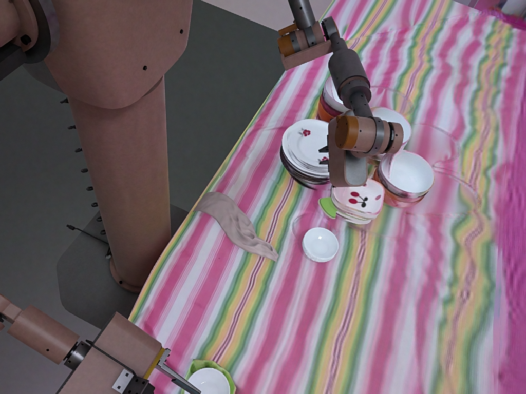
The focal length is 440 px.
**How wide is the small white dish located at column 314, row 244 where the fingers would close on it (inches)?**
3.0 inches

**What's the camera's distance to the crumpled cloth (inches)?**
39.2 inches

